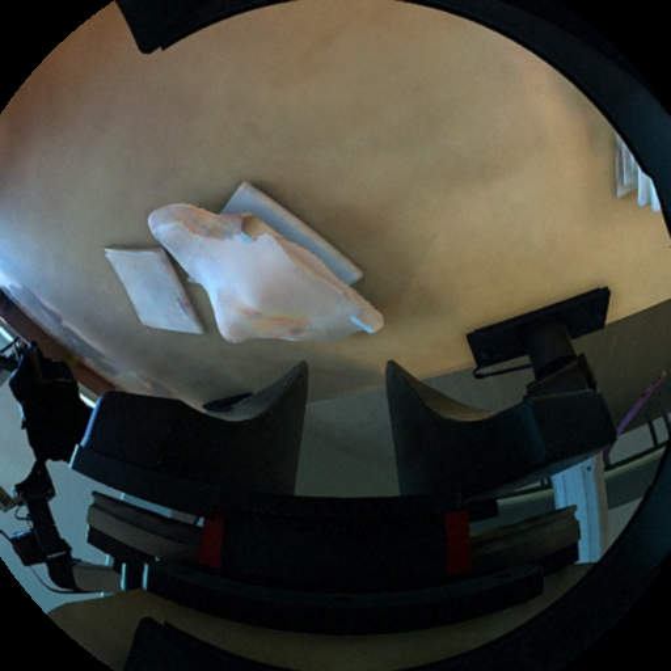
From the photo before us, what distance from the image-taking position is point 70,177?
19.3 cm

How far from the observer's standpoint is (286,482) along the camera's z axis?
9.9 cm

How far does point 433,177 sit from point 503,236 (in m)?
0.093

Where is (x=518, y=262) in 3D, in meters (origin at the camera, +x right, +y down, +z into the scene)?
(0.191, -0.076, 0.239)

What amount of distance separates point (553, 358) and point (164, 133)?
1.499ft

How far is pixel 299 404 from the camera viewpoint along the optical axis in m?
0.125

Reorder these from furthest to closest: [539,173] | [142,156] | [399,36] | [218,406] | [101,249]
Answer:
[218,406], [101,249], [142,156], [539,173], [399,36]

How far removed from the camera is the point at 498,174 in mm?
178

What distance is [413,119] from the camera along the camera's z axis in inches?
6.29

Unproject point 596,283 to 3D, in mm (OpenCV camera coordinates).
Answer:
(322, -64, 229)

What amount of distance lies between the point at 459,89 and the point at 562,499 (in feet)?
1.130

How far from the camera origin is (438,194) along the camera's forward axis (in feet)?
0.674

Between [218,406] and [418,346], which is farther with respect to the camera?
[218,406]

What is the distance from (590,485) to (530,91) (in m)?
0.322

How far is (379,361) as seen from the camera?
0.402 meters

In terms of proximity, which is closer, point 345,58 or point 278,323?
point 345,58

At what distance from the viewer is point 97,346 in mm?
525
